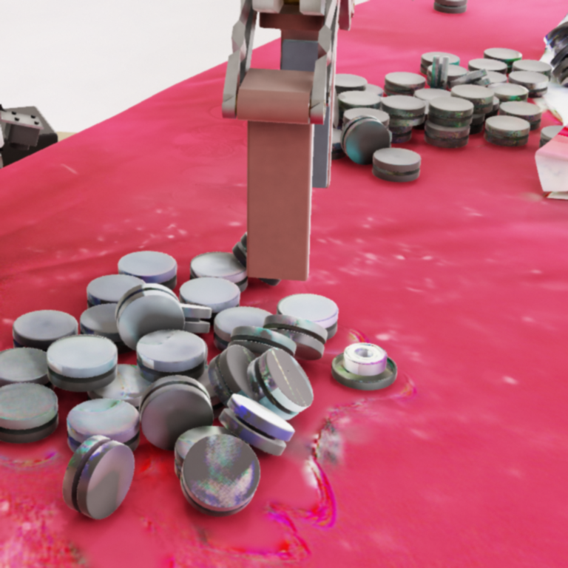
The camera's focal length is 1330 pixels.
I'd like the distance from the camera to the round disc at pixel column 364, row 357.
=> I'd estimate 66.9 cm.
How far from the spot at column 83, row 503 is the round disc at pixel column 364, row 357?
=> roughly 18.2 cm
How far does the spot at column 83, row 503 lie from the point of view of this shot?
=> Depth: 54.5 cm.
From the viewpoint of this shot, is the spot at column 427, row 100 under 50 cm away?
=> no
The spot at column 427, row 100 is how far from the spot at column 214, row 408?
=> Estimated: 46.6 cm.
